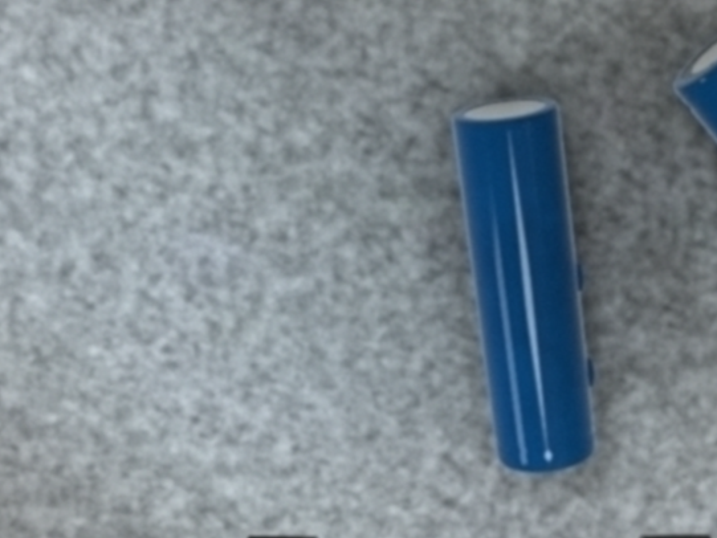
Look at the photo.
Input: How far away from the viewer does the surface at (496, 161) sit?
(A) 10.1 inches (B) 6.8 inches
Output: (A)
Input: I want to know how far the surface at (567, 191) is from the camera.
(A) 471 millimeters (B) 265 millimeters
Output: (B)
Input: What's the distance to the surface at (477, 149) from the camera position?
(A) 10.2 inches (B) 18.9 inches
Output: (A)
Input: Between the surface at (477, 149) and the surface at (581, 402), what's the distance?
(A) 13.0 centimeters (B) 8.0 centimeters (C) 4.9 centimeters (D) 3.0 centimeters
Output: (C)
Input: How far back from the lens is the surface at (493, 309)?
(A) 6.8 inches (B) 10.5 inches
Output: (B)
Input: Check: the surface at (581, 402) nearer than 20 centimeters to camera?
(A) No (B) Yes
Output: (A)
